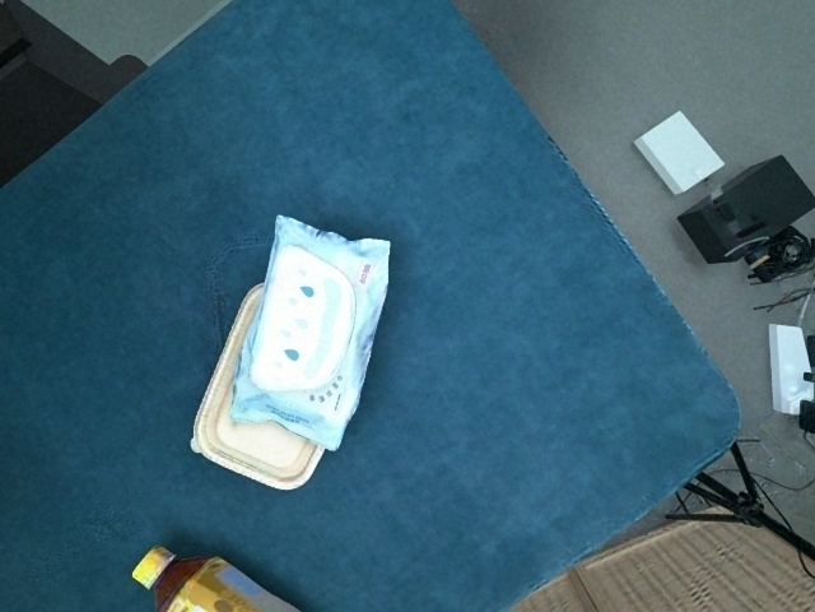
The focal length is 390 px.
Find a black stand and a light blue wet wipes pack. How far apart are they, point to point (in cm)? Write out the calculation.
Black stand: pixel (745, 505), depth ≈ 74.6 cm
Light blue wet wipes pack: pixel (304, 284), depth ≈ 33.8 cm
Gap across the image ≈ 83.9 cm
Depth gap = 74.6 - 33.8 = 40.8 cm
Straight-line distance = √(gap across the image² + depth gap²) = √(83.9² + 40.8²) = 93.3 cm
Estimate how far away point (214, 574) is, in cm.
40.8
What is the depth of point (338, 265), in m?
0.342
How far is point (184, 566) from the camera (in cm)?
40.6
